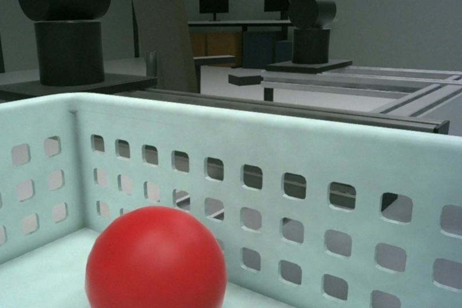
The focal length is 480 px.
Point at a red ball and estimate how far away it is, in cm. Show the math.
Pixel: (138, 283)
Opposite edges: (86, 266), (225, 266)
Apparent span = 225 − 86 = 139 px
Real span ≈ 4.0 cm
Depth = focal length × real span / apparent span = 480 × 4.0 / 139 = 13.8 cm
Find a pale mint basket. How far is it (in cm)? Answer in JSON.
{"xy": [326, 155], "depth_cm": 14.7}
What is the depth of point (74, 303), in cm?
17.5
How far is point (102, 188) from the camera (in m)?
0.221
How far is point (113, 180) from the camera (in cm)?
21.5
